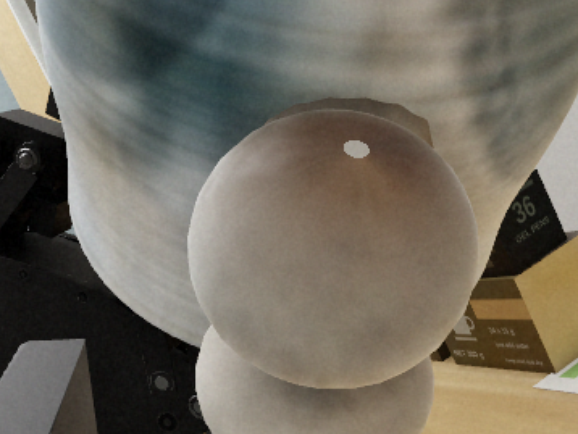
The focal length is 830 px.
**Question:** Alignment to pixel 389,73, two components please: lateral and vertical.
(A) 5 millimeters to the right; 35 millimeters up (B) 5 millimeters to the right; 35 millimeters down
**Answer:** (A) 5 millimeters to the right; 35 millimeters up

**Question:** Can you tell how far pixel 389,73 is from the camera?
(A) 98 millimeters (B) 47 millimeters
**Answer:** (A) 98 millimeters

